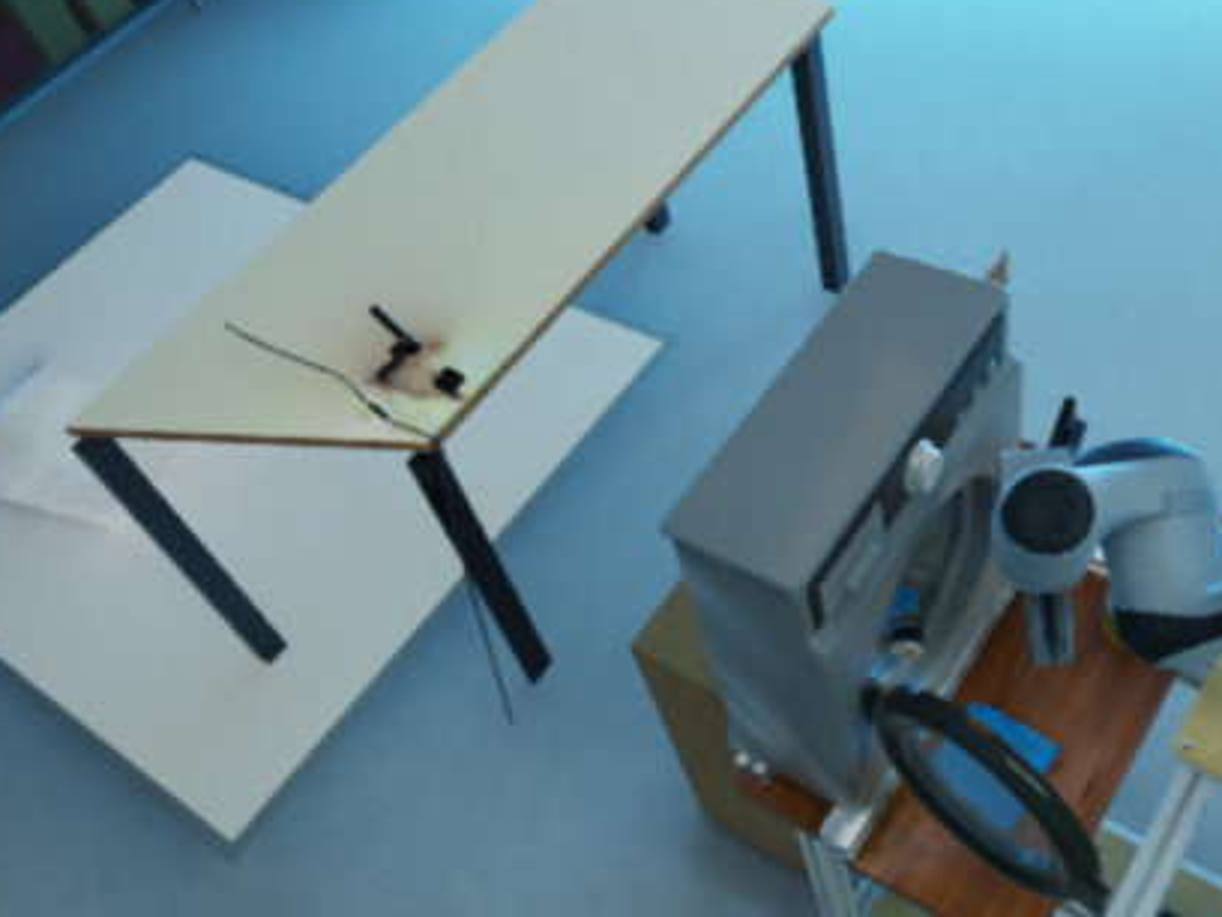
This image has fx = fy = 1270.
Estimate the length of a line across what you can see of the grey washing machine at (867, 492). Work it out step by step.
True size ~ 51.6 cm
Endpoints: (731, 717), (996, 282)
Size in pixels = sqrt((996 - 731)**2 + (717 - 282)**2) = 509 px
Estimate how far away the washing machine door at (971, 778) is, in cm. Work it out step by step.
True size ~ 27.9 cm
Endpoints: (876, 683), (1106, 913)
Size in pixels = sqrt((1106 - 876)**2 + (913 - 683)**2) = 325 px
Distance = focal length * true size / size in pixels = 1270 * 27.9 / 325 = 109.0 cm
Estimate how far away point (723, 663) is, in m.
1.257
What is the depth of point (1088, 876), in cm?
107.5
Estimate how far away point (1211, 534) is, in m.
0.994
